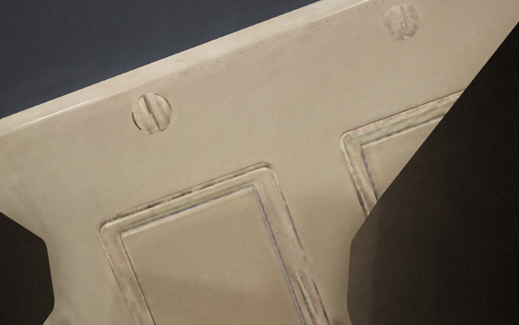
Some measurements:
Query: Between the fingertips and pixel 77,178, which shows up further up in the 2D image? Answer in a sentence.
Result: In the 2D image, pixel 77,178 appears further up.
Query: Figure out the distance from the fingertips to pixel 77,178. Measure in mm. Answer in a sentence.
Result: Pixel 77,178 sits 29 mm from the gripper's fingertips.
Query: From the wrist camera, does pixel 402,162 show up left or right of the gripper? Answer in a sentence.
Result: The lateral correction needed for pixel 402,162 is to the right.
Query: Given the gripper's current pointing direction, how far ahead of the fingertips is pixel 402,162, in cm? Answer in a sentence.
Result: Moving straight along its axis, the tool tip reaches the level of pixel 402,162 after 1.4 cm.
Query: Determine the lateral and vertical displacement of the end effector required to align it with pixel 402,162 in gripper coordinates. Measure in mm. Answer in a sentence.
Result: Aligning the claw with pixel 402,162 in the gripper frame takes 34 mm right and 13 mm up.
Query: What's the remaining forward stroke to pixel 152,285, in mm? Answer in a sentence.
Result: Depth-wise, along the approach, pixel 152,285 lies in front of the fingers by 9 mm.
